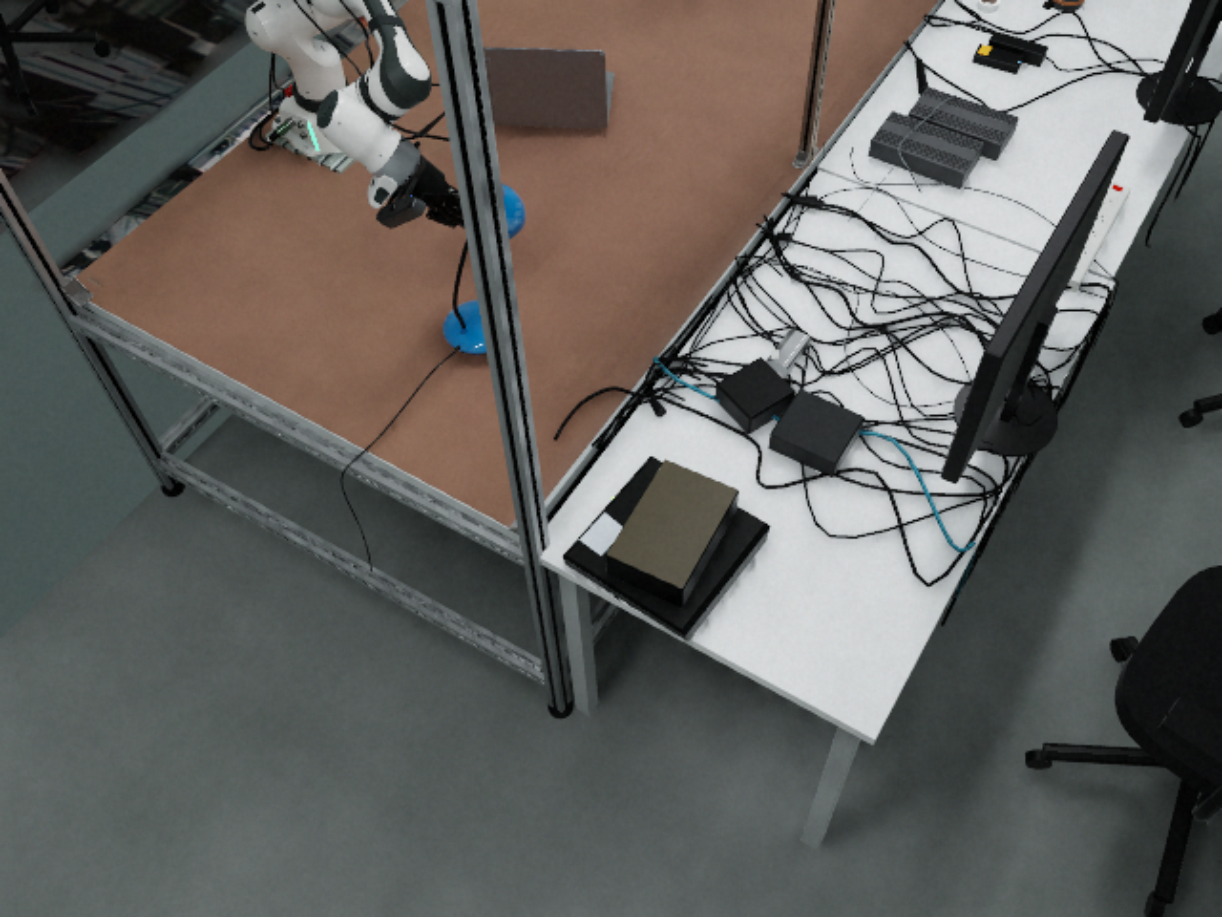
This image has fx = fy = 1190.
the box near (650, 543) physical width: 0.16 m.
greater camera distance (the desk cables near (978, 333), the box near (650, 543)): The desk cables.
Euclidean the box near (650, 543)–the desk cables near (978, 333): 0.89 m.
est. length of the box near (650, 543): 0.24 m.
